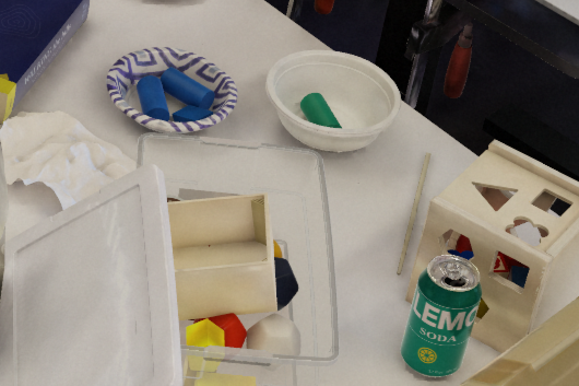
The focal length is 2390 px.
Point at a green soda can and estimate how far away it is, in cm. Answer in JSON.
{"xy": [426, 354], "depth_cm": 242.1}
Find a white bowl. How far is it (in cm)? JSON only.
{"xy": [366, 100], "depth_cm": 277.2}
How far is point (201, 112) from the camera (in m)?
2.71
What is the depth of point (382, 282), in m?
2.56
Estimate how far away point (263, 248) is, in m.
2.49
